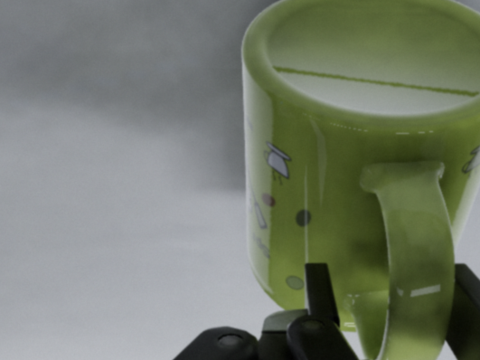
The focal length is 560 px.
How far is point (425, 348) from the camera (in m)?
0.152
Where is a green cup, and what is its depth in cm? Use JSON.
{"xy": [381, 101], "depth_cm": 15.2}
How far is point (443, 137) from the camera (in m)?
0.145
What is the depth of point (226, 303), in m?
0.350
